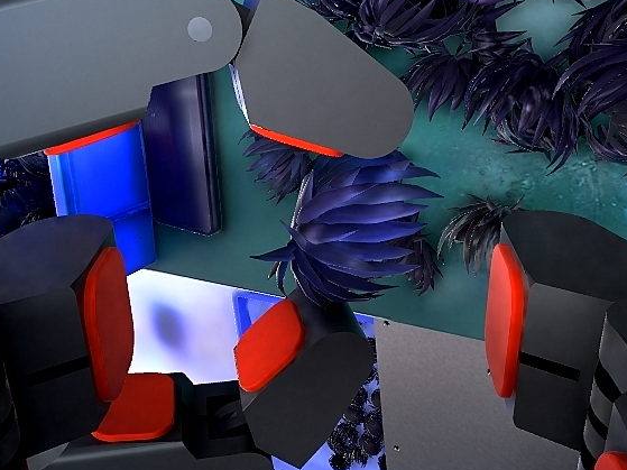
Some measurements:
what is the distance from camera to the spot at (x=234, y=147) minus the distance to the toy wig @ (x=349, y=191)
About 27.3 centimetres
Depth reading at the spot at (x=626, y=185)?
About 29.2 centimetres
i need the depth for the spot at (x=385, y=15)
About 27.0 centimetres
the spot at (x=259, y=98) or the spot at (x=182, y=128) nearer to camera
The spot at (x=259, y=98)
